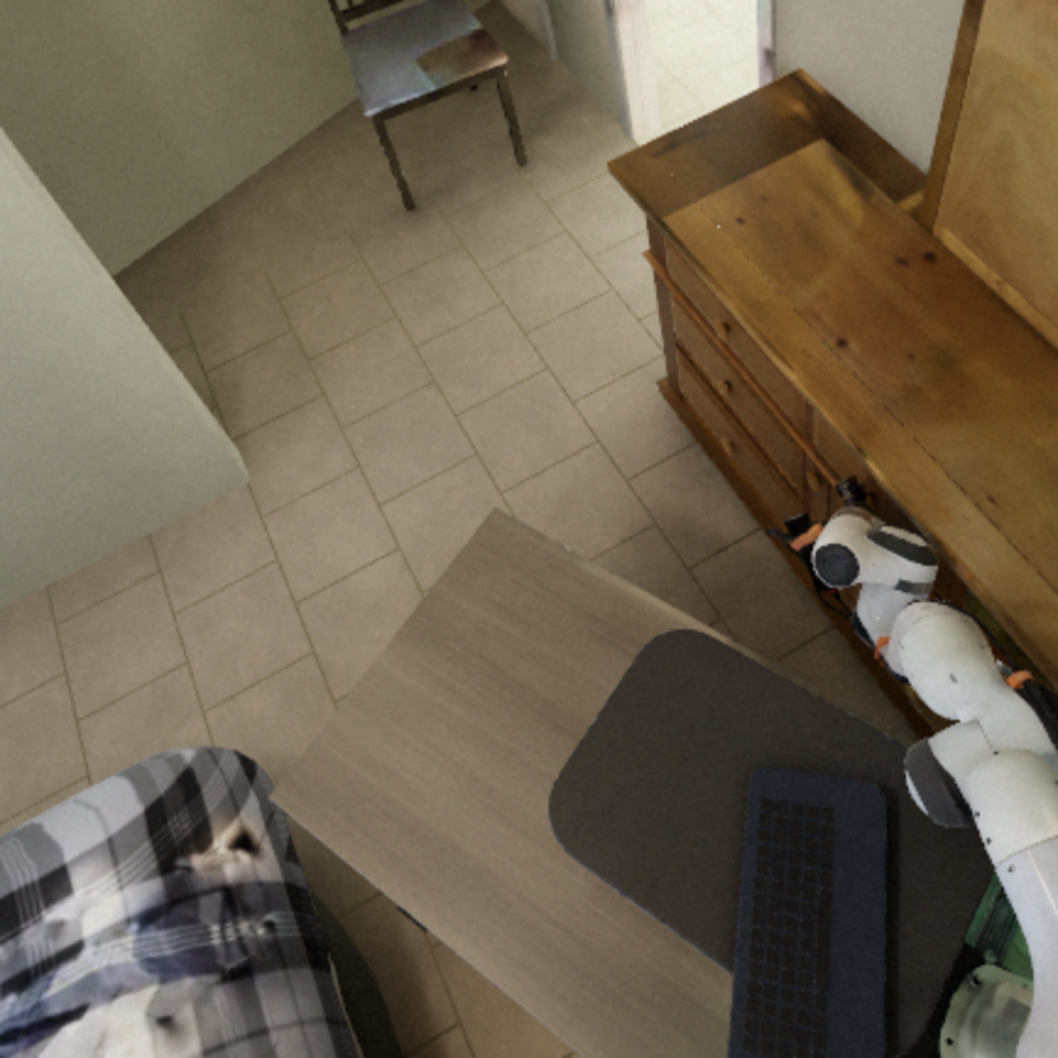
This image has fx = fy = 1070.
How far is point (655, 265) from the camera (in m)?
2.46
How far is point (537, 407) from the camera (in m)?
2.99
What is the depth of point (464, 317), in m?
3.24
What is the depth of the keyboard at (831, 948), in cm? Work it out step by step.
True span ≈ 16.8 cm
Edges: (737, 941), (884, 953)
Span in the image = √((884 − 737)² + (953 − 941)²) = 147 px
Distance from the camera = focal length × true span ÷ span in the image = 1070 × 16.8 ÷ 147 = 122.3 cm
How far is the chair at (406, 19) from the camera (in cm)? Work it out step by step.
True span ≈ 40.8 cm
Edges: (343, 43), (461, 0)
Span in the image = √((461 − 343)² + (43 − 0)²) = 126 px
Distance from the camera = focal length × true span ÷ span in the image = 1070 × 40.8 ÷ 126 = 346.5 cm
